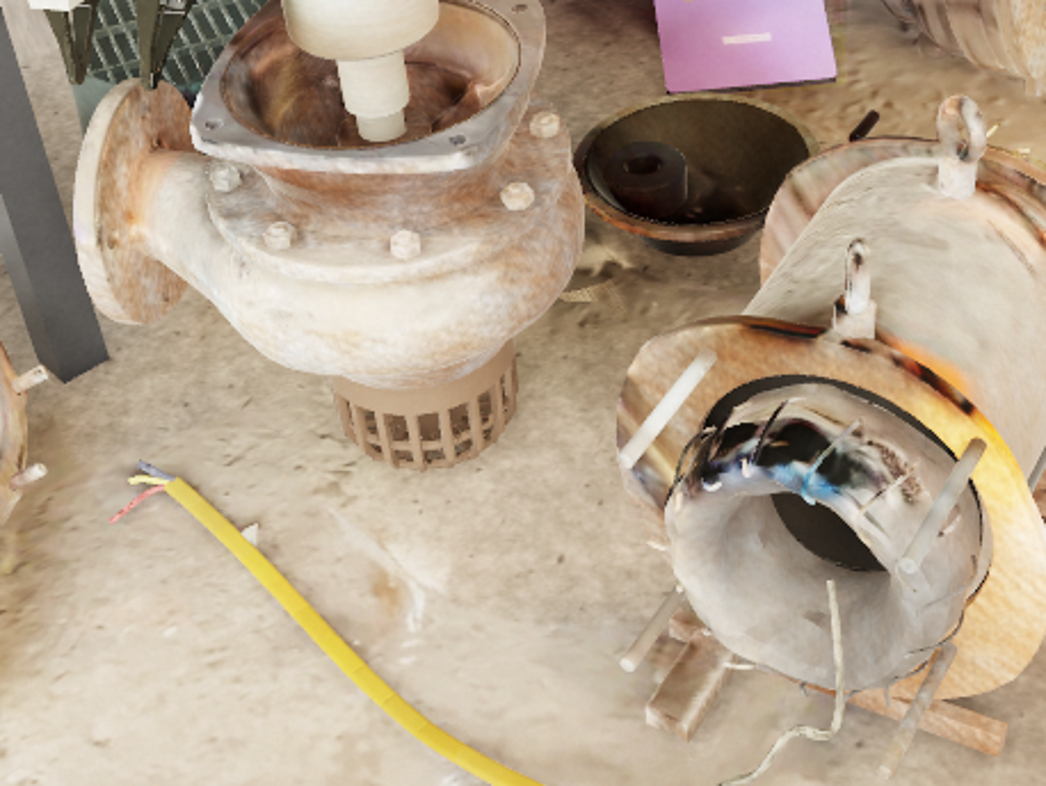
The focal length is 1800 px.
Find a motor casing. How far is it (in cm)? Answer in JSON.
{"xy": [832, 432], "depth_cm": 102.8}
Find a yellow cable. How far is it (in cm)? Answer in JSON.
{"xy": [298, 611], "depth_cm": 129.1}
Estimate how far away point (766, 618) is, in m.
1.117
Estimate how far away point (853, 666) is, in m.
1.082
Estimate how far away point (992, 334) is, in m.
1.084
